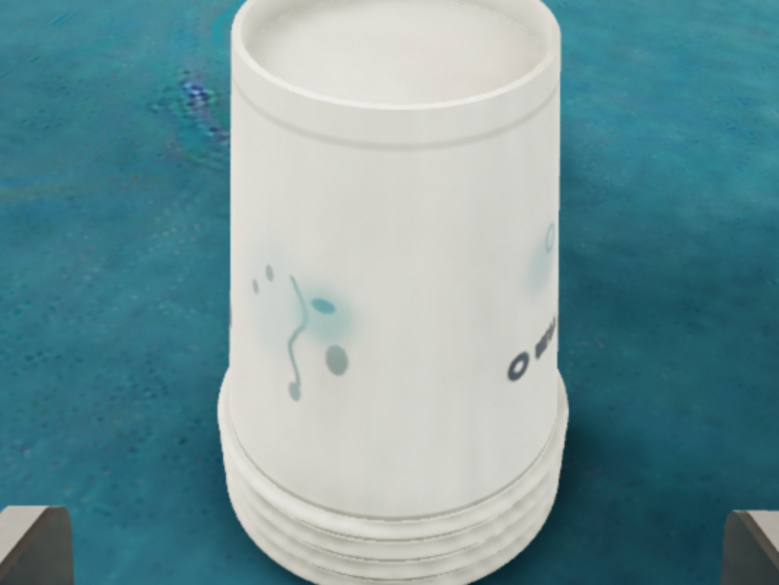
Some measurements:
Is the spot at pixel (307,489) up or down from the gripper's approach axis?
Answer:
down
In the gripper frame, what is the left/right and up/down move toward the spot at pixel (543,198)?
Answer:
right by 2.3 cm; up by 4.5 cm
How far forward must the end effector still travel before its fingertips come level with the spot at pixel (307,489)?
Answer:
around 5.2 cm
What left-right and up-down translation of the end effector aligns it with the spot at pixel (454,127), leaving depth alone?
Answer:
right by 0.8 cm; up by 5.7 cm
